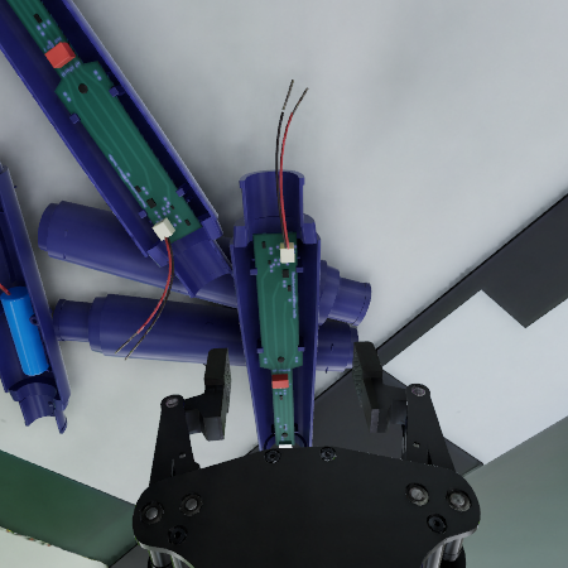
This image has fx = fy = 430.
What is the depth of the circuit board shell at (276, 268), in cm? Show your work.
Real span ≈ 3.8 cm
Edges: (233, 272), (320, 266)
Span in pixels = √((320 − 233)² + (272 − 266)²) = 87 px
Depth = focal length × real span ÷ span in pixels = 430 × 3.8 ÷ 87 = 18.8 cm
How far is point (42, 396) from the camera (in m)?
0.264
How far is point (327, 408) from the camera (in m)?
0.276
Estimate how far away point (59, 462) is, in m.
0.309
